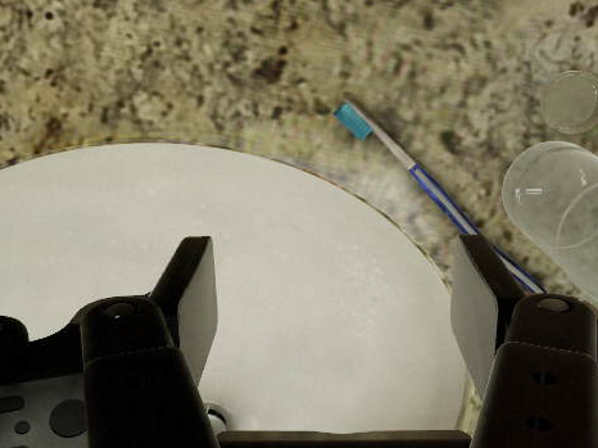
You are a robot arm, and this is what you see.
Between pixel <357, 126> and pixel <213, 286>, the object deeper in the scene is pixel <357, 126>.
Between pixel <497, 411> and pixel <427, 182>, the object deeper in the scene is pixel <427, 182>.
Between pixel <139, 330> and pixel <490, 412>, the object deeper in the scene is pixel <139, 330>.
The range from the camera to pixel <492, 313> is 11.4 centimeters.
